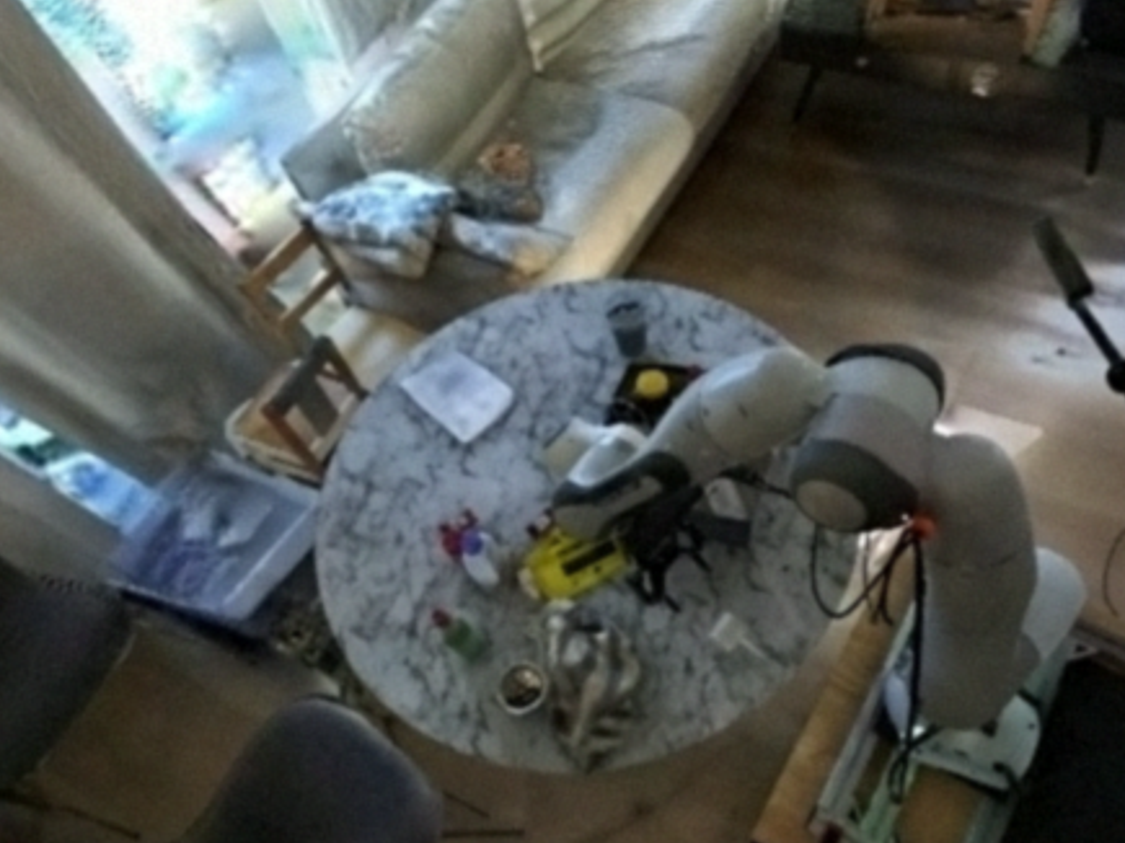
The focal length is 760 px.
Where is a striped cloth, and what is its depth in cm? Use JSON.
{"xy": [588, 665], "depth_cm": 119.0}
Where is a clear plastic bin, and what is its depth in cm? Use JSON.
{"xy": [239, 508], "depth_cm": 228.0}
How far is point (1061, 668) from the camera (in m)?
1.194
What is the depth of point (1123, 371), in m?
1.159
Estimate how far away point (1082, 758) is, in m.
1.147
